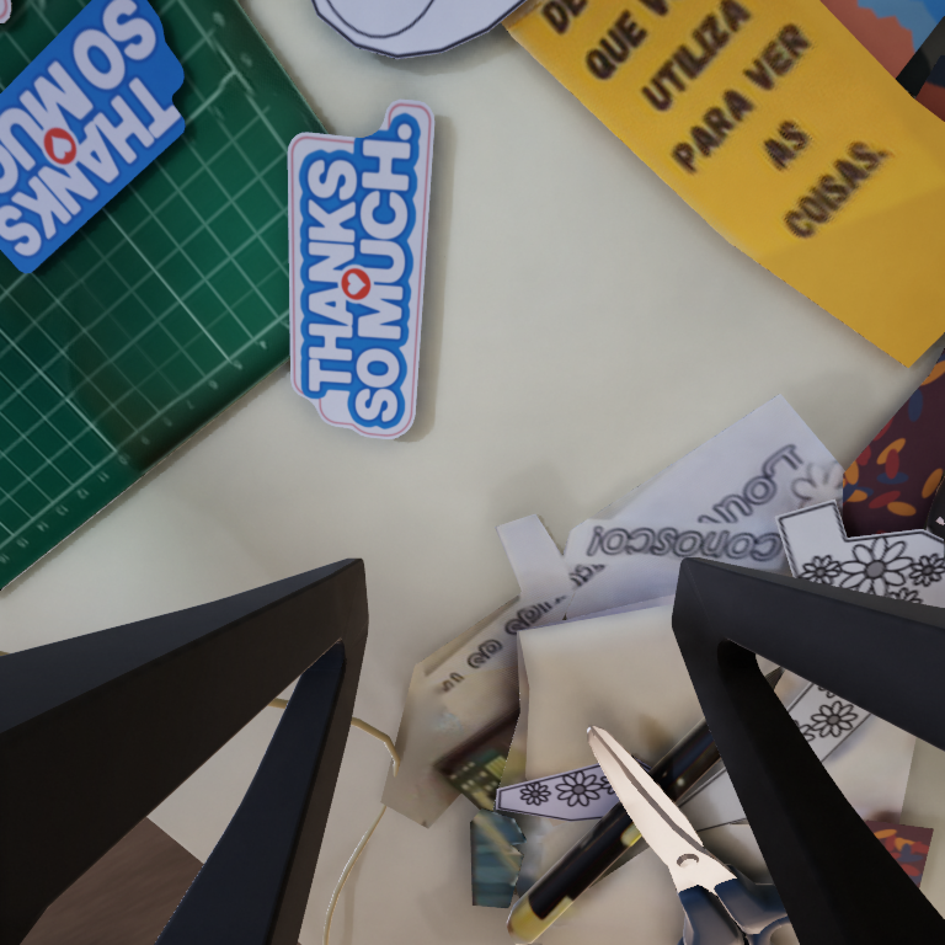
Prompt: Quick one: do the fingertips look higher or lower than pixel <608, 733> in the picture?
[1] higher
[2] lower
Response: 1

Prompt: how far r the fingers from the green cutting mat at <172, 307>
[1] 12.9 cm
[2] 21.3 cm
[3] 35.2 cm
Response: 1

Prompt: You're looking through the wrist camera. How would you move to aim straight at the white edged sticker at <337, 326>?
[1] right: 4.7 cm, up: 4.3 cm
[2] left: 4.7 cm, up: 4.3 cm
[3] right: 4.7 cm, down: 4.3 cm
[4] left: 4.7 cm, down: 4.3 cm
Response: 2

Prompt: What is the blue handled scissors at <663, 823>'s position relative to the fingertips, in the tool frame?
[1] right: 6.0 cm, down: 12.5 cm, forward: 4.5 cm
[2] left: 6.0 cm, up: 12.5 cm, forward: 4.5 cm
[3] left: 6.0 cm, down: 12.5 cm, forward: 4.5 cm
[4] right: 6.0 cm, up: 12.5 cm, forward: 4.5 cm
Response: 1

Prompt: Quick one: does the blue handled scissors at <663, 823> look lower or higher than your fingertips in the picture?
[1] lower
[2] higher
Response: 1

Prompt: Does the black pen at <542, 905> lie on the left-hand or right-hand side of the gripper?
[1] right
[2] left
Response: 1

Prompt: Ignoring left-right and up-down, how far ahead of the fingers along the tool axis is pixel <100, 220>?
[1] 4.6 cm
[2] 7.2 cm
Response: 2

